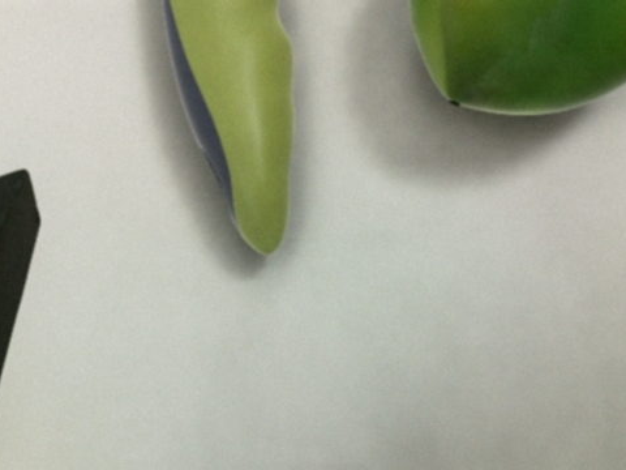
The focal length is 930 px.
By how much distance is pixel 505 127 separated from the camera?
0.772 feet

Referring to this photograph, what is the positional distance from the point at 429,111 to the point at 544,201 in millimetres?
37

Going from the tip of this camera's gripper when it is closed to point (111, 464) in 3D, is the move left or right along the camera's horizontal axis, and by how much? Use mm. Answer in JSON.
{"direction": "left", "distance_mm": 58}

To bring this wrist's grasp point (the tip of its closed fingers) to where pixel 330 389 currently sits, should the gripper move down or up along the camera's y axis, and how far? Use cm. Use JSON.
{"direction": "down", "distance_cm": 4.1}

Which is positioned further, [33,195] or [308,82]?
[308,82]

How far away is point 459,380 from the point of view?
22.5 cm

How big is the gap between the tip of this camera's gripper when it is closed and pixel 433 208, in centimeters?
11.0

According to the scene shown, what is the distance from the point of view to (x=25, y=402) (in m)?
0.222

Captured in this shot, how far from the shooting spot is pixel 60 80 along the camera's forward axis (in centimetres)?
23.5

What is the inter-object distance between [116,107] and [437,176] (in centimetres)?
8.2

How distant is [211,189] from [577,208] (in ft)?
0.301

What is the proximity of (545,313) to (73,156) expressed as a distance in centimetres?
12.3

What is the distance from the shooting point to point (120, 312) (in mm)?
226

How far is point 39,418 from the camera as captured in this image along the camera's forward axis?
0.727 ft

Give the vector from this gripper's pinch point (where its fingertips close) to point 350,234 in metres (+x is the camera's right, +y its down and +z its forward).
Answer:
(-0.001, 0.004, 0.107)

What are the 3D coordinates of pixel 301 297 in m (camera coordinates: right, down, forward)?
(-0.003, 0.015, 0.227)

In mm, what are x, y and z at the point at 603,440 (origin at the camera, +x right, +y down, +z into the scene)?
(70, 50, 223)

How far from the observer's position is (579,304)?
0.228m

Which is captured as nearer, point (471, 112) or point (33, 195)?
point (33, 195)

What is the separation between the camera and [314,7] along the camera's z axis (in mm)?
239

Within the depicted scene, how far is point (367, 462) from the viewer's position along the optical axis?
0.726 ft

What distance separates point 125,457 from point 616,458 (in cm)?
11.7

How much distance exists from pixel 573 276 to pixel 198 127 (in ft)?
0.324

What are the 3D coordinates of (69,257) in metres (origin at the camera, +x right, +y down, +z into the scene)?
(-0.059, 0.006, 0.228)

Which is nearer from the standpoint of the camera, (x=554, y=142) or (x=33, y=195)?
(x=33, y=195)
